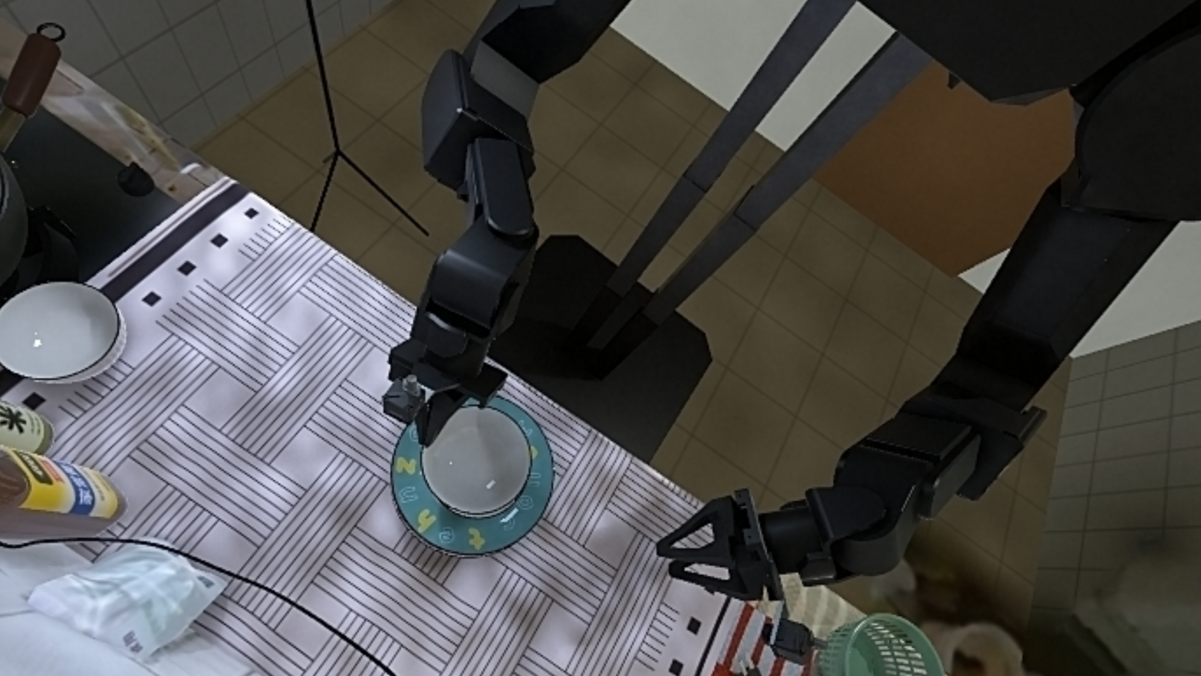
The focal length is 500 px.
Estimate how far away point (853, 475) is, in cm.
45.6
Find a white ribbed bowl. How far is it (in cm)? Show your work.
Pixel: (489, 450)
Opposite edges: (437, 499), (518, 425)
Span in pixels = √((518 - 437)² + (499 - 425)²) = 110 px
Real span ≈ 11.7 cm
Depth = focal length · real span / span in pixels = 500 · 11.7 / 110 = 53.2 cm
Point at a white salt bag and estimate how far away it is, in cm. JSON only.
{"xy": [123, 605], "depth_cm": 43.0}
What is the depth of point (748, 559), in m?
0.45
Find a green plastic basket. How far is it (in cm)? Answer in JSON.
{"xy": [853, 654], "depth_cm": 69.4}
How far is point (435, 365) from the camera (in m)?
0.45
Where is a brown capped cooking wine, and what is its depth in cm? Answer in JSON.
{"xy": [14, 491], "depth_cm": 39.4}
